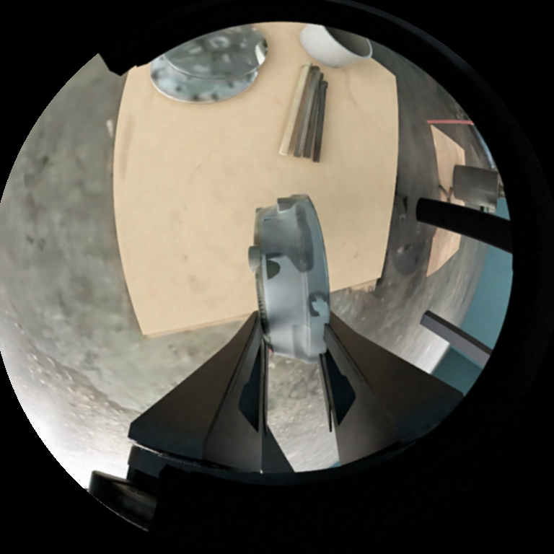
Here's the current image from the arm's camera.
Do we move right or left to line up with the long metal bolts near [312, 97]? Reply in plain English.
Answer:
From the hand's current position, the long metal bolts near [312, 97] is to the right.
the depth at the long metal bolts near [312, 97]? Reply in plain English.
Answer:
The long metal bolts near [312, 97] sits 136 mm from the camera.
